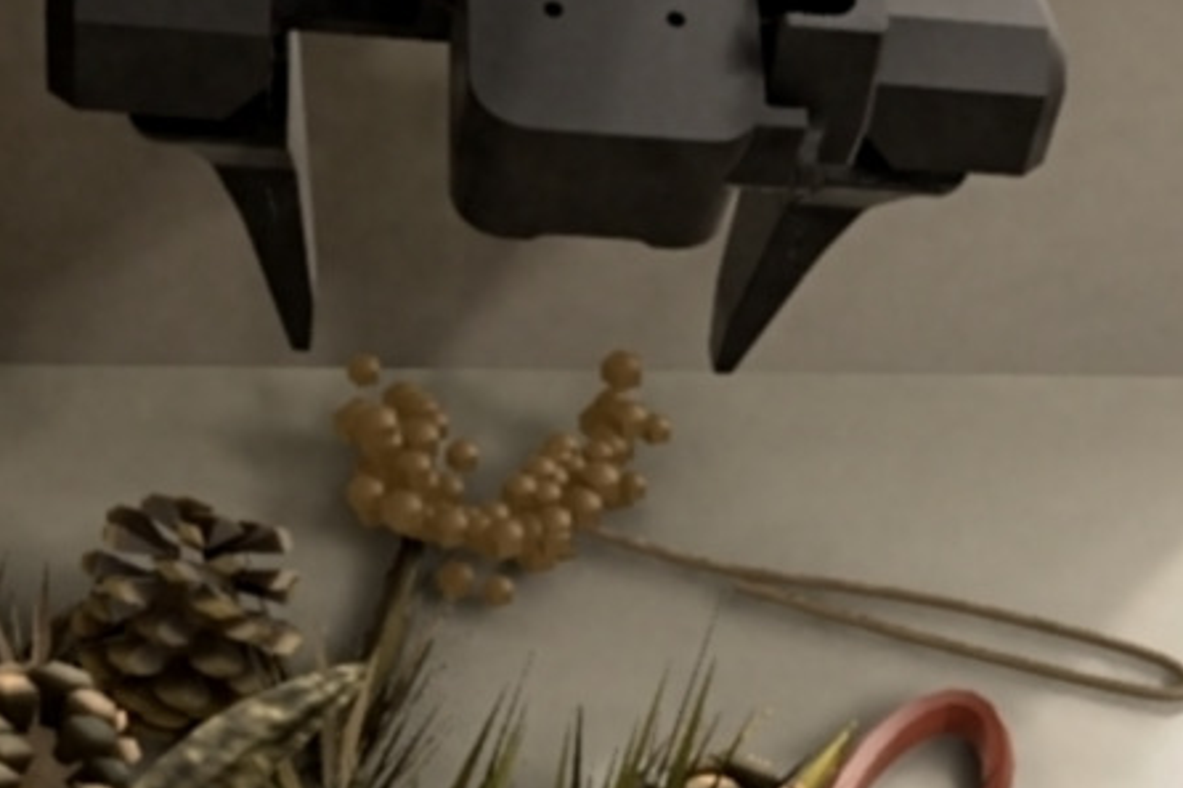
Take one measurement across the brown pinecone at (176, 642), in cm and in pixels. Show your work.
Real span ~ 4.8 cm
Opposite edges: (144, 734), (222, 515)
Span in pixels = sqrt((222 - 144)**2 + (734 - 515)**2) = 232 px
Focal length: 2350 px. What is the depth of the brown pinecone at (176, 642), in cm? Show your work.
Depth = focal length * real span / span in pixels = 2350 * 4.8 / 232 = 48.6 cm
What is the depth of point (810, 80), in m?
0.377
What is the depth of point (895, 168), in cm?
44.2
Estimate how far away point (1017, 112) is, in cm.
43.7
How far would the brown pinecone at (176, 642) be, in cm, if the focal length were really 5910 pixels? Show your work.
Depth = focal length * real span / span in pixels = 5910 * 4.8 / 232 = 122.3 cm
